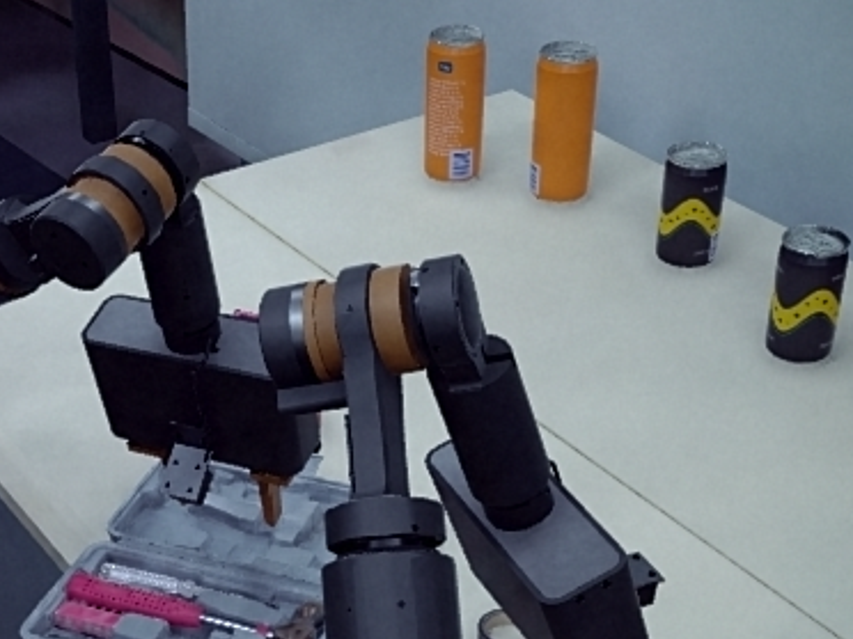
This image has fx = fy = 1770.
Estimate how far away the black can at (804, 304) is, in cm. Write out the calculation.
Actual size ≈ 11.3 cm
Edges: (795, 363), (818, 225)
Size in the image = sqrt((818 - 795)^2 + (363 - 225)^2) = 140 px
Distance = focal length * actual size / size in the image = 1770 * 11.3 / 140 = 142.9 cm
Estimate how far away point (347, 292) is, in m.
0.810
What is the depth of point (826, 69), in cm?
163.2
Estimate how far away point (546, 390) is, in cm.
142.8
